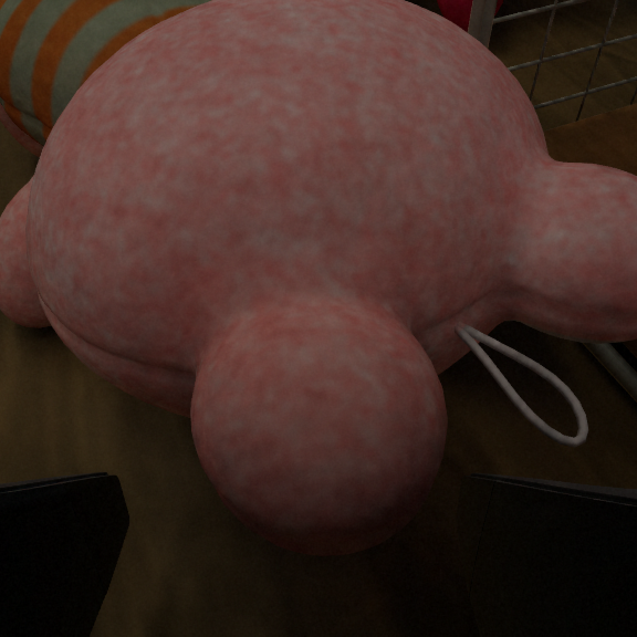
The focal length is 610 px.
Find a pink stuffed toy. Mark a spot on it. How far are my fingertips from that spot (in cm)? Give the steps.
Where the fingertips would meet: pixel (287, 466), depth ≈ 10.2 cm
Pink stuffed toy: pixel (256, 258), depth ≈ 8.8 cm
Forward = object depth − fingertip depth = 8.8 − 10.2 = -1.4 cm
Right of the fingertips ≈ -0.4 cm
Down from the fingertips ≈ -3.3 cm
Total distance = √(forward² + right² + down²) = √((-1.4)² + (-0.4)² + (-3.3)²) = 3.6 cm
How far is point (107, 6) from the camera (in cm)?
14.5
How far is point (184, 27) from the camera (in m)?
0.103
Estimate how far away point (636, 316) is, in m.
0.101
